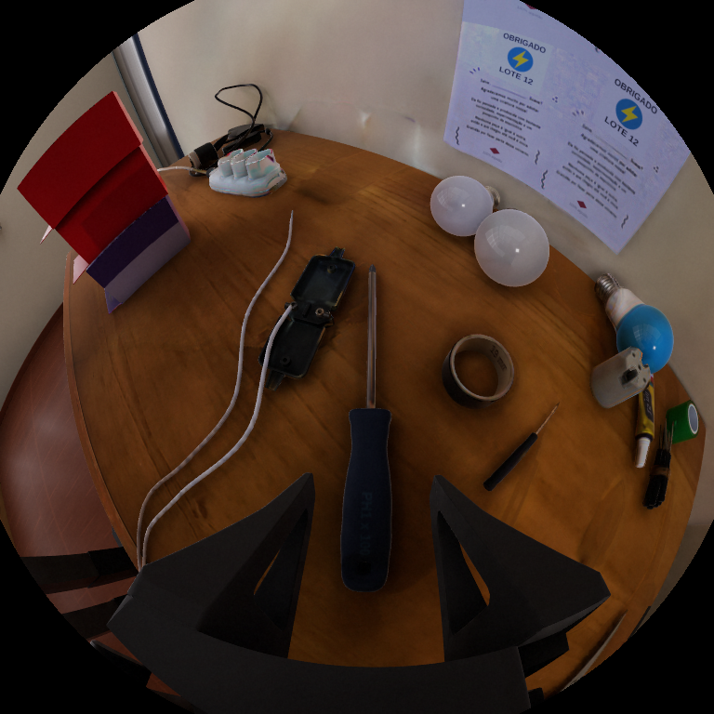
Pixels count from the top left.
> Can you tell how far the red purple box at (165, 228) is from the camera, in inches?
It's about 7.6 inches away.
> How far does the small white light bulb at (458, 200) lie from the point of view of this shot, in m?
0.170 metres.
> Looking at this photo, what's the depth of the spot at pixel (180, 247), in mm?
221 millimetres, roughly.
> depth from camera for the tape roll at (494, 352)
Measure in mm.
The depth is 156 millimetres.
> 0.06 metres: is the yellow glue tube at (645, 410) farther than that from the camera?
Yes
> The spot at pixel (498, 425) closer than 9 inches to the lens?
Yes
